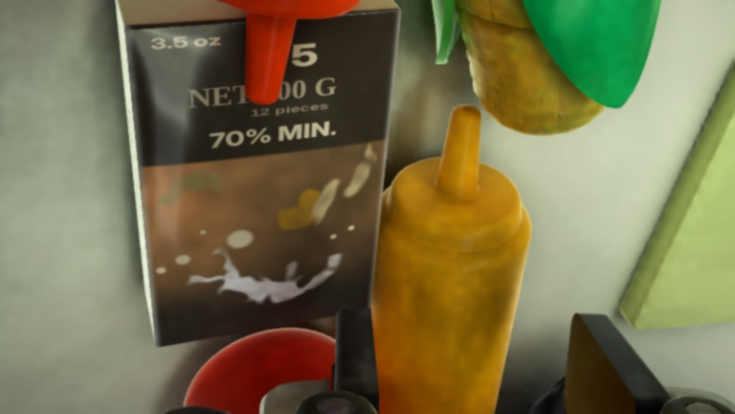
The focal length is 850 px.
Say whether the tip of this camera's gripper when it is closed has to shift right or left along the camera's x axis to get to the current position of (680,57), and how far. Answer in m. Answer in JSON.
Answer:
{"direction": "right", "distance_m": 0.057}

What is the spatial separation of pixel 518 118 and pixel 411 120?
35 mm

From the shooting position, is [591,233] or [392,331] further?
[591,233]

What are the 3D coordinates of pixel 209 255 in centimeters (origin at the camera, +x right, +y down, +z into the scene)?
(-3.2, 1.0, 17.0)

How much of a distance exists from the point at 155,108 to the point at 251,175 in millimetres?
23

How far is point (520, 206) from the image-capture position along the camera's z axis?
0.603 feet

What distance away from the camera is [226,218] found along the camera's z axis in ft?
0.545

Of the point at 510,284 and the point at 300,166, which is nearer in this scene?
the point at 300,166

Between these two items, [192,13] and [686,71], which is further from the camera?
[686,71]

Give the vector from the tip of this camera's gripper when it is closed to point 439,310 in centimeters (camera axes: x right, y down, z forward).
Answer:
(-0.5, -0.7, 1.2)

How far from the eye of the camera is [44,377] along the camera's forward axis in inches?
8.00

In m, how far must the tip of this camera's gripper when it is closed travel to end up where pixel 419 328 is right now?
0.019

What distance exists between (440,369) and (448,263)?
0.102ft

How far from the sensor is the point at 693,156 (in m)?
0.230

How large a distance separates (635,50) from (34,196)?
0.121 m

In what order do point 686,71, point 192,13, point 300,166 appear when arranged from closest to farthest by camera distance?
point 192,13 → point 300,166 → point 686,71

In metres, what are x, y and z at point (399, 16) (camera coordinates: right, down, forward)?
(0.006, -0.035, 0.154)

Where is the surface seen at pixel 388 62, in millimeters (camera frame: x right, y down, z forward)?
(4, -27, 159)

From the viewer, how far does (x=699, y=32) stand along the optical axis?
206 millimetres

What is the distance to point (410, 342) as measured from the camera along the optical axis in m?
0.192

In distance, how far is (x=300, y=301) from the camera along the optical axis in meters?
0.186

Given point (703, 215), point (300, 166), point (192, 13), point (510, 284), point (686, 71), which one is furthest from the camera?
point (703, 215)

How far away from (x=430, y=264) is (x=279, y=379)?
48 mm

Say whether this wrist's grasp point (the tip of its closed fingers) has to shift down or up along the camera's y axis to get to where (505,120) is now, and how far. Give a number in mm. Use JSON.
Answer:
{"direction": "up", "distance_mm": 47}

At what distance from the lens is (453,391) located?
199 mm

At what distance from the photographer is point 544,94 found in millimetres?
158

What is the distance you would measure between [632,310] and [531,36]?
0.439 ft
